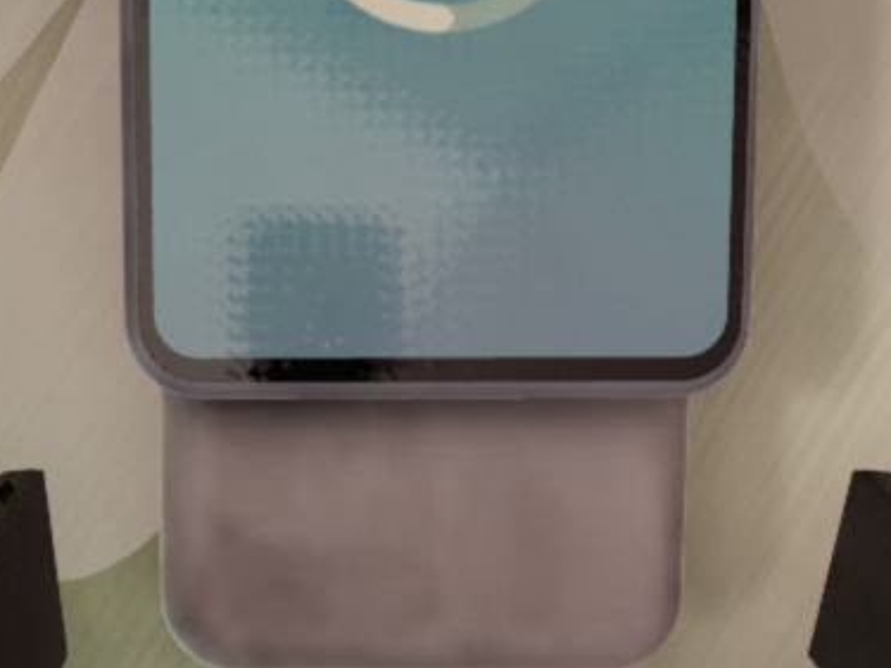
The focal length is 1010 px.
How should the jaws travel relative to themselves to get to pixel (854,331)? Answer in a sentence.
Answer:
For the jaws to reach pixel (854,331), they need to travel 7.2 cm to the right, 1.0 cm up and 3.2 cm forward.
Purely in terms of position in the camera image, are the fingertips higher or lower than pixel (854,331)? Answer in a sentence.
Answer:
In the camera image, the fingertips appear lower than pixel (854,331).
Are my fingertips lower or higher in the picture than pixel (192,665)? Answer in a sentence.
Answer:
In the picture, the fingertips appear higher than pixel (192,665).
